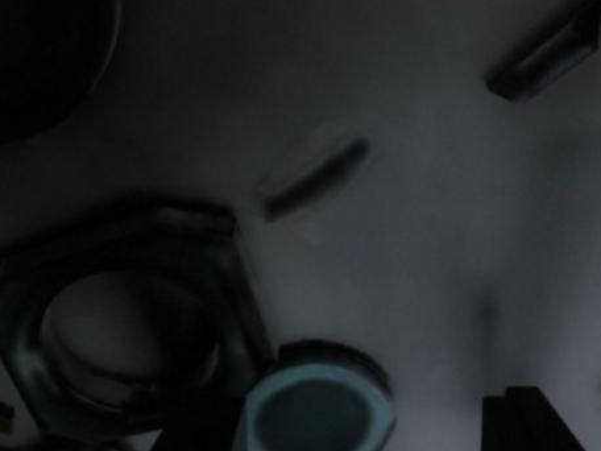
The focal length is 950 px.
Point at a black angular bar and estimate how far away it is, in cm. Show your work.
Location: (580, 36)
Opposite edges: (503, 98), (600, 17)
Span in the image = √((600 − 503)² + (98 − 17)²) = 126 px
True span ≈ 1.4 cm
Distance = focal length × true span ÷ span in the image = 950 × 1.4 ÷ 126 = 10.6 cm
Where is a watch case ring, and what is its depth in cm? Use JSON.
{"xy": [158, 240], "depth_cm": 11.5}
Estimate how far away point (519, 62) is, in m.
0.109
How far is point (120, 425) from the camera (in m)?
0.130
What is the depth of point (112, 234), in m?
0.117
